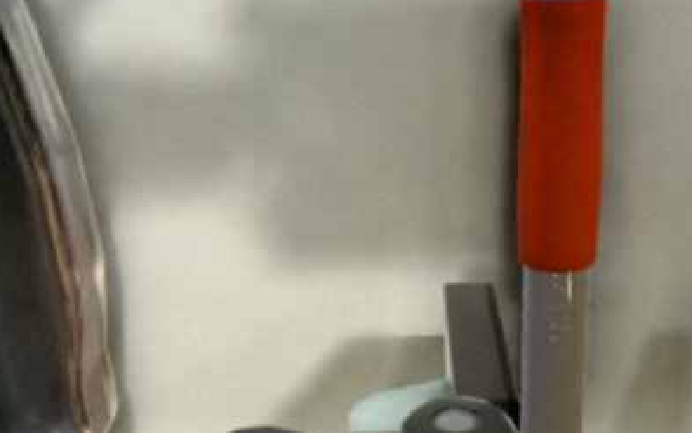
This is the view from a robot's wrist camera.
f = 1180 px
[request] Looking at this photo, is the surface at (37, 275) or the surface at (239, 373) farther from where the picture was taken?
[reply] I think the surface at (239, 373).
[request] Find how much deeper the surface at (167, 322) is than the grey pen at (560, 33) in this image.
[reply] 0.027 metres behind.
[request] How far back from the lens is the surface at (543, 79)?
[reply] Roughly 0.162 metres.
